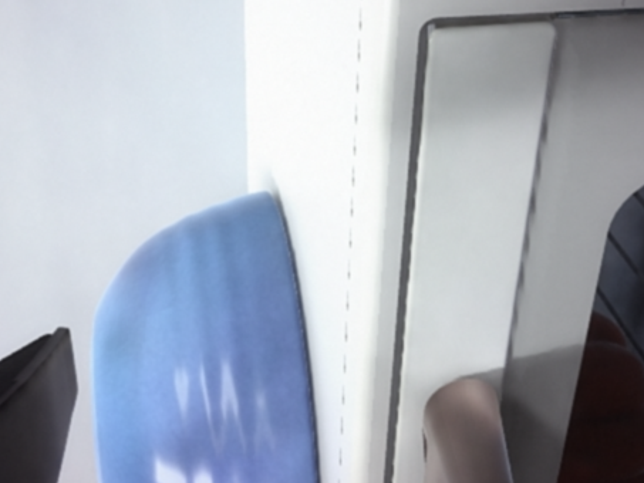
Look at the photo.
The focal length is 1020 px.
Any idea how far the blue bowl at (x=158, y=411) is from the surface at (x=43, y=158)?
42.2 centimeters

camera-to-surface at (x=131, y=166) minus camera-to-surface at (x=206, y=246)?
38.1 centimeters

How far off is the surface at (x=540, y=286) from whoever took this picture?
19.6 centimeters

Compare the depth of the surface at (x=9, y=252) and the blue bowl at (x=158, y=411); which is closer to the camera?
the blue bowl at (x=158, y=411)

